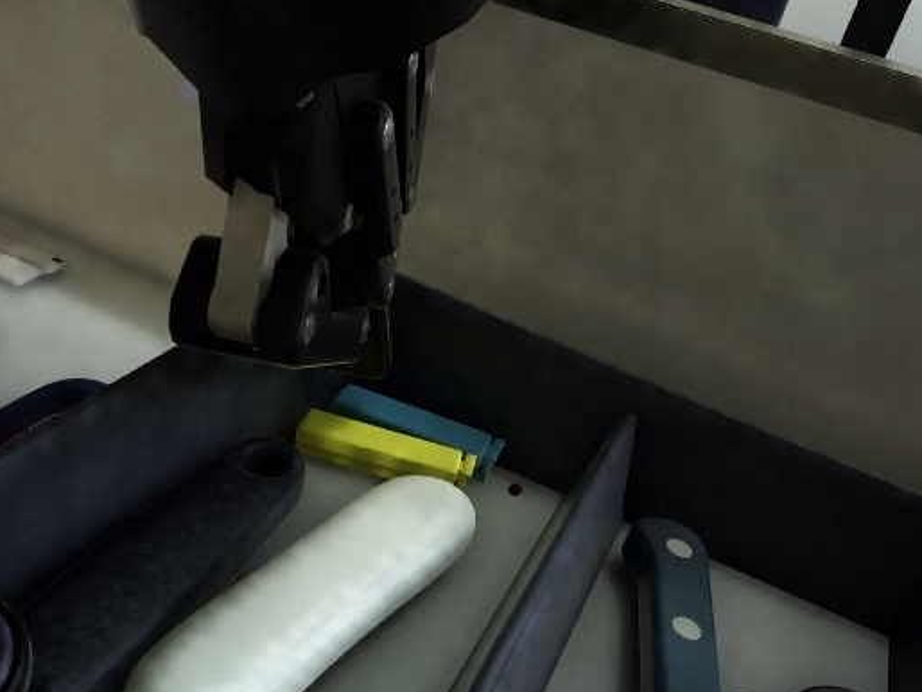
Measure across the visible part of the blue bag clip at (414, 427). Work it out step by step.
Real size ≈ 5.6 cm
Edge pixels: (337, 394), (494, 462)
Size in pixels = √((494 − 337)² + (462 − 394)²) = 171 px
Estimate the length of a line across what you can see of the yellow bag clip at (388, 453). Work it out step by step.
Real size ≈ 5.5 cm
Edge pixels: (298, 428), (469, 477)
Size in pixels = √((469 − 298)² + (477 − 428)²) = 178 px
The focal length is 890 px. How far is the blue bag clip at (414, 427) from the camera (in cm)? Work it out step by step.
Distance = focal length × real size / size in pixels = 890 × 5.6 / 171 = 29.1 cm
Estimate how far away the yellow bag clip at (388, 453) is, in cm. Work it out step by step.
Distance = focal length × real size / size in pixels = 890 × 5.5 / 178 = 27.5 cm
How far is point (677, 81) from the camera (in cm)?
25.6
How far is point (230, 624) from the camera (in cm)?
19.0
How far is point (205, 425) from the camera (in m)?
0.244
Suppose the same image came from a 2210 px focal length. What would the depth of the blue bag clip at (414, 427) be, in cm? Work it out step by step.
Distance = focal length × real size / size in pixels = 2210 × 5.6 / 171 = 72.4 cm
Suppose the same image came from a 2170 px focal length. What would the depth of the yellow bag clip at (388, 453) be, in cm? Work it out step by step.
Distance = focal length × real size / size in pixels = 2170 × 5.5 / 178 = 67.1 cm
